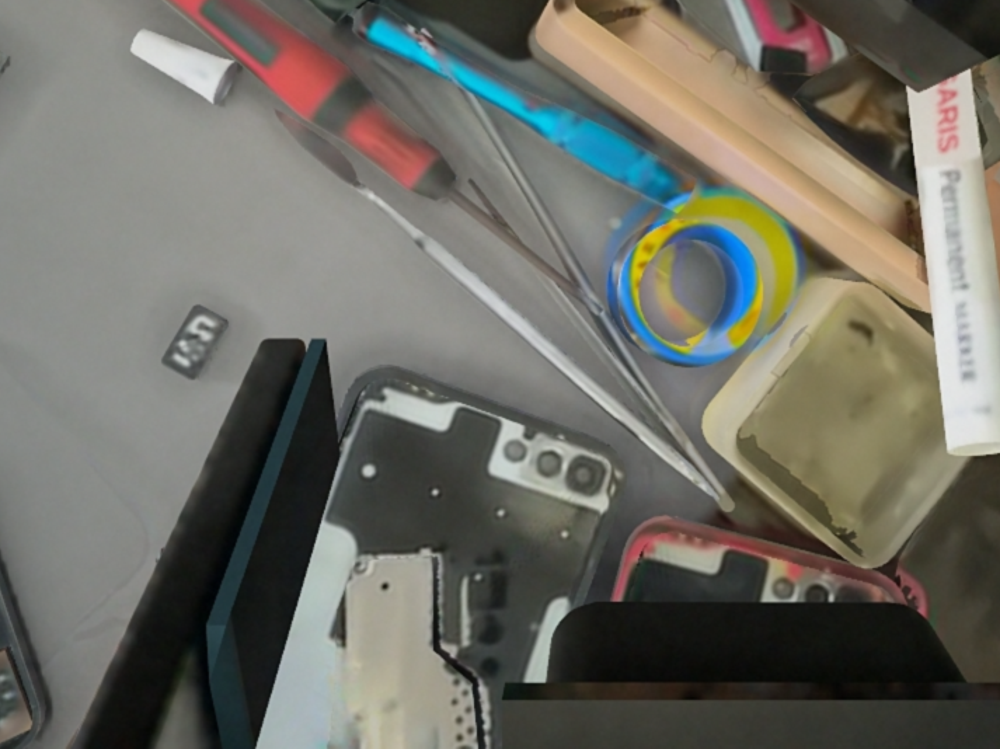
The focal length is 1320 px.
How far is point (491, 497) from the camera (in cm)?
32.3
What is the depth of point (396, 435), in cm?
31.9
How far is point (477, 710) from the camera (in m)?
0.322
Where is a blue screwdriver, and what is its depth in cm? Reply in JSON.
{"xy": [551, 124], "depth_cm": 31.8}
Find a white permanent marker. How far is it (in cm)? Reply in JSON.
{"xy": [965, 192], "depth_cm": 28.3}
